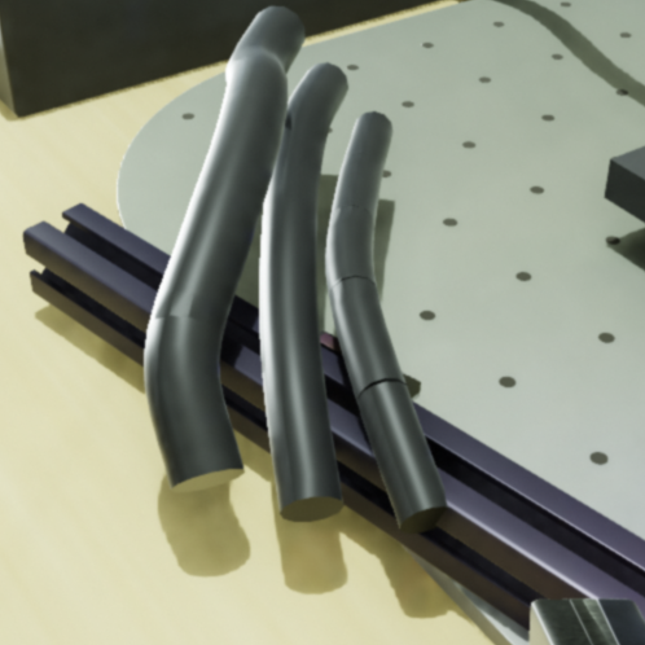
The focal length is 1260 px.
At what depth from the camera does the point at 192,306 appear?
12.98 inches

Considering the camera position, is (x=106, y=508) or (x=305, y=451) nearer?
(x=305, y=451)

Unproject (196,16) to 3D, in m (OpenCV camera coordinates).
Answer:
(-0.054, -0.131, 0.550)

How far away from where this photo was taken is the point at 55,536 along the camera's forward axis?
1.109 feet

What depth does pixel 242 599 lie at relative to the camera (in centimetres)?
32.1

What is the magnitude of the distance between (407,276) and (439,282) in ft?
0.04

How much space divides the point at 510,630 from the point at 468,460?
0.143 ft

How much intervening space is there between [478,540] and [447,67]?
0.30 metres

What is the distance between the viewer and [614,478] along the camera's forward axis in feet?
1.14

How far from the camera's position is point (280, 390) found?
326 mm

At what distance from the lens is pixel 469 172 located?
1.579 feet

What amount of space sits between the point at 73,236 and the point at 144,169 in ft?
0.25

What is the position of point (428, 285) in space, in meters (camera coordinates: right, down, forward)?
(0.035, -0.012, 0.422)

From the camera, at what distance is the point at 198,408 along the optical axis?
0.32 metres

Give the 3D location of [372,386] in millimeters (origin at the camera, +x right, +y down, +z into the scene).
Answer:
(13, 16, 322)

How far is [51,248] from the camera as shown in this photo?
1.297ft

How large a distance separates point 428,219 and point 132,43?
0.17 m

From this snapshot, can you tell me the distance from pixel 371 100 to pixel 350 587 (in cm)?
26.0

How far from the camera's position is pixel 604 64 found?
0.56 meters
